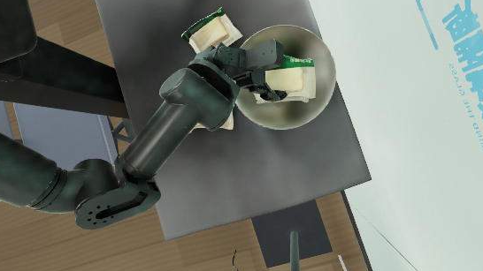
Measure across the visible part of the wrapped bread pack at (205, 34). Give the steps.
Real span ~ 14.8 cm
Endpoints: (190, 44), (229, 20)
Span in the image = sqrt((229 - 190)**2 + (44 - 20)**2) = 46 px
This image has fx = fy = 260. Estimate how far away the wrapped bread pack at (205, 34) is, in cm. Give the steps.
Depth = focal length * real span / span in the image = 260 * 14.8 / 46 = 83.7 cm
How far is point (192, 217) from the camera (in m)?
0.872
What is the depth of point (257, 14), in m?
0.853
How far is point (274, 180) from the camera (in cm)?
82.9
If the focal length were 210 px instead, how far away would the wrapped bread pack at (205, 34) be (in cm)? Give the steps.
Depth = focal length * real span / span in the image = 210 * 14.8 / 46 = 67.6 cm
